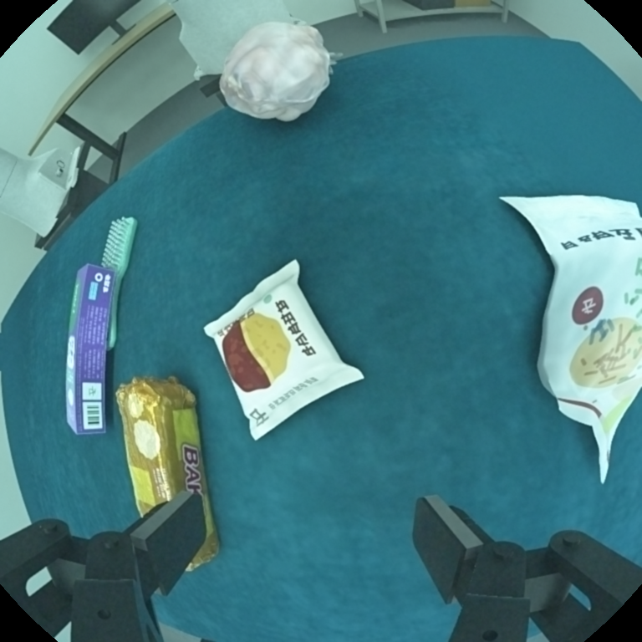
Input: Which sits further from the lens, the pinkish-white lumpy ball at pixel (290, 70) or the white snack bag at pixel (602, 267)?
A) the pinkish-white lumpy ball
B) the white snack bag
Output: A) the pinkish-white lumpy ball
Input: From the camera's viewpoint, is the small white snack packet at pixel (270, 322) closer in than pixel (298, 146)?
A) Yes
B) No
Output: A) Yes
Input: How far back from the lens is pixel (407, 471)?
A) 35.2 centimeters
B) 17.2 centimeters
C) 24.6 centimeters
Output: B) 17.2 centimeters
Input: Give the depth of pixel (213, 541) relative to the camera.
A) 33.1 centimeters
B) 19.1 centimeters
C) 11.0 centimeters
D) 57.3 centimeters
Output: B) 19.1 centimeters
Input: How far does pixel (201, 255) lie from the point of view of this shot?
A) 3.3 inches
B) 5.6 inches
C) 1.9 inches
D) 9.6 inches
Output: D) 9.6 inches
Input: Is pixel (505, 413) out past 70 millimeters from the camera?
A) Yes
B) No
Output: A) Yes
